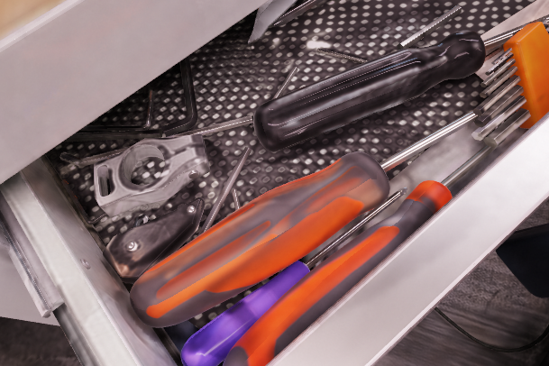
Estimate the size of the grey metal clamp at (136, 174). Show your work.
Actual size ≈ 5.4 cm
Edge pixels: (93, 188), (207, 152)
Apparent size = √((207 - 93)² + (188 - 152)²) = 120 px
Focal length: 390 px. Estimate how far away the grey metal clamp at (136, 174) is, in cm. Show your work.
Depth = focal length · actual size / apparent size = 390 · 5.4 / 120 = 17.6 cm
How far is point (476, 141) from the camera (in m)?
0.183
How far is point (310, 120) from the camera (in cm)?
17.3
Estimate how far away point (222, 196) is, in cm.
17.9
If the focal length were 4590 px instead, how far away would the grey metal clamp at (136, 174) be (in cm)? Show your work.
Depth = focal length · actual size / apparent size = 4590 · 5.4 / 120 = 206.6 cm
